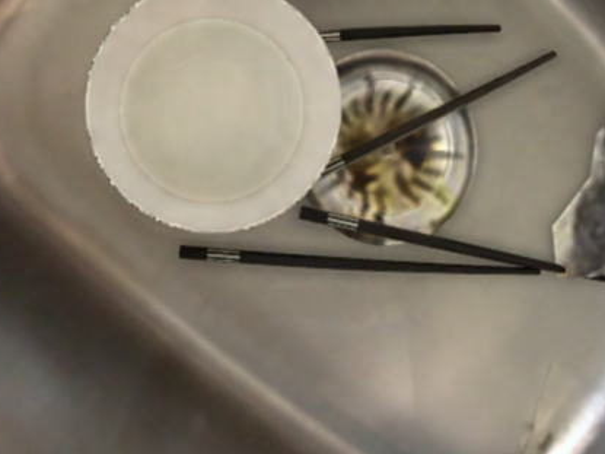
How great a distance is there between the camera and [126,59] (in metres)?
0.266

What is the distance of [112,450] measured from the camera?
0.181 meters

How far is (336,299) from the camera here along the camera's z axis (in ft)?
1.103

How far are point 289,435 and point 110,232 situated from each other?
158 mm

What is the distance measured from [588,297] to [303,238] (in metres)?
0.213

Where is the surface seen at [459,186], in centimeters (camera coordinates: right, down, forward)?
(9.8, -2.4, 33.9)

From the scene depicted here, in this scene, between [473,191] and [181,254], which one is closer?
[181,254]

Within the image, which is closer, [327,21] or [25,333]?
[25,333]

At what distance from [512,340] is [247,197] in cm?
20.8

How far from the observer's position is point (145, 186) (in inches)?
10.69

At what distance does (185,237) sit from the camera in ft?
1.042

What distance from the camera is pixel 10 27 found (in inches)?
11.16

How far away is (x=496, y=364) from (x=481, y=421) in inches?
1.64

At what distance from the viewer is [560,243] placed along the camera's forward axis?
1.157ft

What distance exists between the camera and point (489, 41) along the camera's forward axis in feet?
1.107

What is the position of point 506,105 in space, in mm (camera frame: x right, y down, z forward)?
(134, -76, 344)

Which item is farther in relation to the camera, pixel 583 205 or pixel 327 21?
pixel 583 205
